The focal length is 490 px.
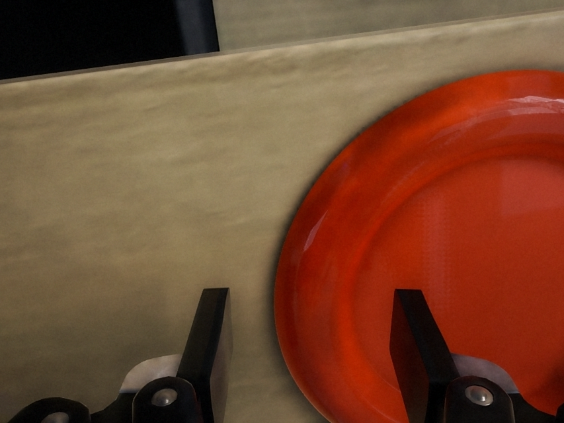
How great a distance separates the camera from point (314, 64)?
0.453 ft

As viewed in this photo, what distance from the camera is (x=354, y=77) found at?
14.1 cm

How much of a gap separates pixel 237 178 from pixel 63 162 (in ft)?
0.16

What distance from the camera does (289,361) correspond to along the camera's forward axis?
166mm

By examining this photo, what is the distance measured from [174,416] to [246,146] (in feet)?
0.26

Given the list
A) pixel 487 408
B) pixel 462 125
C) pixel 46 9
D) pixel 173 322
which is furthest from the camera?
pixel 46 9

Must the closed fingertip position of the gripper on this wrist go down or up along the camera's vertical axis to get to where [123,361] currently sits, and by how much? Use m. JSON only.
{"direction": "down", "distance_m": 0.021}

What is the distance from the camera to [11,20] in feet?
2.69

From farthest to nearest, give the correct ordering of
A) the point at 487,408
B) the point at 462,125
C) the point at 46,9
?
the point at 46,9 → the point at 462,125 → the point at 487,408

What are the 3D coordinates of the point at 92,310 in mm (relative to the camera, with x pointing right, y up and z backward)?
(-60, -32, -158)

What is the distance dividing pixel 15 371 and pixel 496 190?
0.17 m

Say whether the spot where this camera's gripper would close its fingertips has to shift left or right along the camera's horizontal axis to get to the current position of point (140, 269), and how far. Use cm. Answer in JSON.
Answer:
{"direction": "left", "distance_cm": 5.3}

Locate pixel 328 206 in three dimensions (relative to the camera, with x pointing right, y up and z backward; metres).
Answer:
(0.014, 0.001, -0.144)

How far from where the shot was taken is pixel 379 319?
0.17m

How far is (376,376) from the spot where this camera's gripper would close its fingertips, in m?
0.05

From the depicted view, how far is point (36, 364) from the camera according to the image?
163 mm

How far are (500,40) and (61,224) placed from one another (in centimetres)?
14.0

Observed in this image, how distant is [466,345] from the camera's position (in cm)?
17.3

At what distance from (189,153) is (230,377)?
0.08m

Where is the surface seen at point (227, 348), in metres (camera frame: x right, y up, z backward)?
(-0.014, -0.036, -0.128)

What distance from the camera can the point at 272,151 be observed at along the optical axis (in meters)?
0.15

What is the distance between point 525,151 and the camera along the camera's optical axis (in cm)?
14.7

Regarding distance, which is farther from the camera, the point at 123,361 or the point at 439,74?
the point at 123,361

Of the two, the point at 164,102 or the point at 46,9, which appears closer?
the point at 164,102

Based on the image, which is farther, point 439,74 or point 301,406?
point 301,406

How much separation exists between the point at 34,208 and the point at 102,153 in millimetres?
26

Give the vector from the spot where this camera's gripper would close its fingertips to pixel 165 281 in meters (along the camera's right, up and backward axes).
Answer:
(-0.045, 0.007, -0.017)
